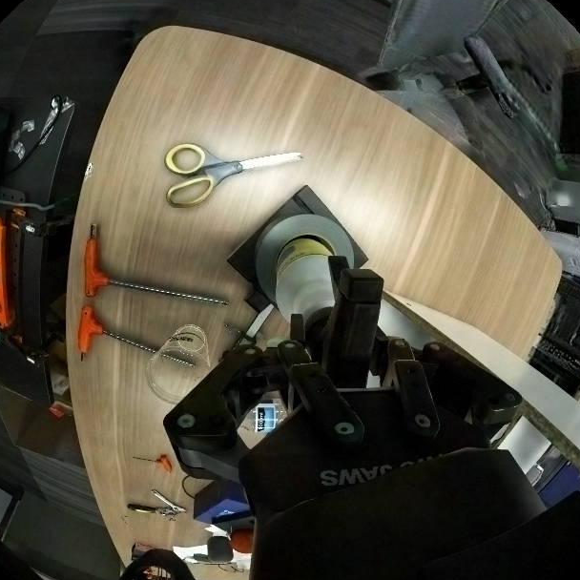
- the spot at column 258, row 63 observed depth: 30.0 centimetres
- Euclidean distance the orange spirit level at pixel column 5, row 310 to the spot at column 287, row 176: 52.3 centimetres
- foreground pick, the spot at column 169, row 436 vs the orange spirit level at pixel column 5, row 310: The spot at column 169, row 436
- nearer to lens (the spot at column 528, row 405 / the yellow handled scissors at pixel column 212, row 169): The spot at column 528, row 405
